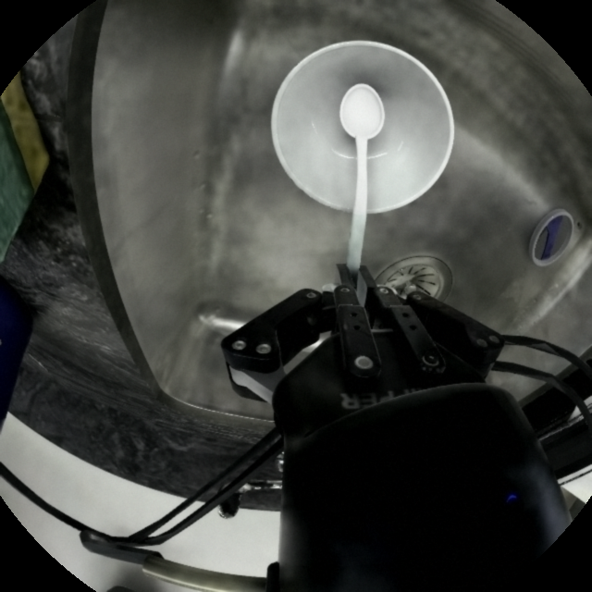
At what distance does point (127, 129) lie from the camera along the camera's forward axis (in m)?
0.08

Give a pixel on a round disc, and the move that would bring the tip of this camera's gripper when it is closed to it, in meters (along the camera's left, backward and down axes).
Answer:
(554,233), offset (-0.299, -0.013, -0.068)

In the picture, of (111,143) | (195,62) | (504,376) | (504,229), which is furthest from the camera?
(504,376)

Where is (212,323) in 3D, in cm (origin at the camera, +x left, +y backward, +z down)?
(11.1, -31.3, 3.6)

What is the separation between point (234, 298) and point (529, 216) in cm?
38.7

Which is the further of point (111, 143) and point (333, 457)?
point (111, 143)

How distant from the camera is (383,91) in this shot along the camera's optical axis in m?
0.13

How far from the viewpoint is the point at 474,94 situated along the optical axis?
11.7 centimetres

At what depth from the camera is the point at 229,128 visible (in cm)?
16.1

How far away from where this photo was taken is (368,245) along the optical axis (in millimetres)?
244

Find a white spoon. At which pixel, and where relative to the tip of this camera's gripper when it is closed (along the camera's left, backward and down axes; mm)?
(365, 102), offset (-10, 46, -119)

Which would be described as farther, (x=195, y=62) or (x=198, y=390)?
(x=198, y=390)

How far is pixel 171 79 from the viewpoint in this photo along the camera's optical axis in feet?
0.28

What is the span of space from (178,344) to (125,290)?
145 millimetres

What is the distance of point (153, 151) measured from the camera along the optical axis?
0.11 meters

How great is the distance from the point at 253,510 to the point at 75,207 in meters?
0.41

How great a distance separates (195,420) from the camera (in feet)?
0.79

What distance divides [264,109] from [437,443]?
21.4 centimetres

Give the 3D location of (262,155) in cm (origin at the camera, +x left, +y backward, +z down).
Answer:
(2.8, -18.1, -11.7)
